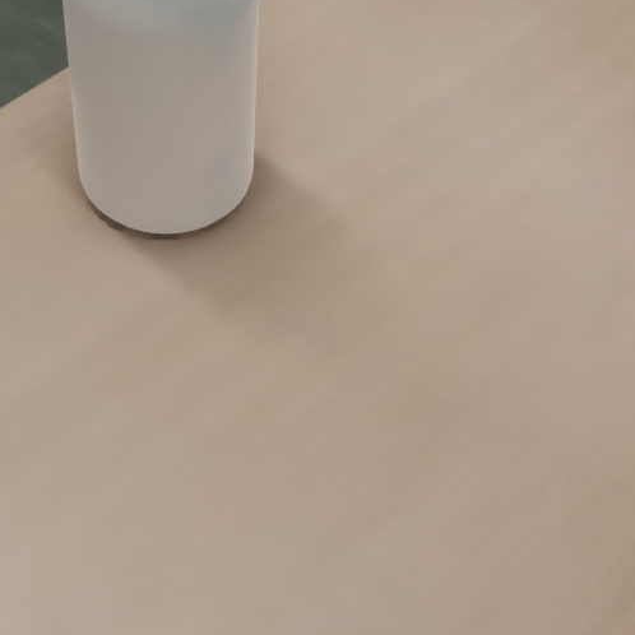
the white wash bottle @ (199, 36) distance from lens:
391 mm
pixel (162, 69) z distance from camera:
396 mm
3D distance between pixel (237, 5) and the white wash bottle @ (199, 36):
13 mm
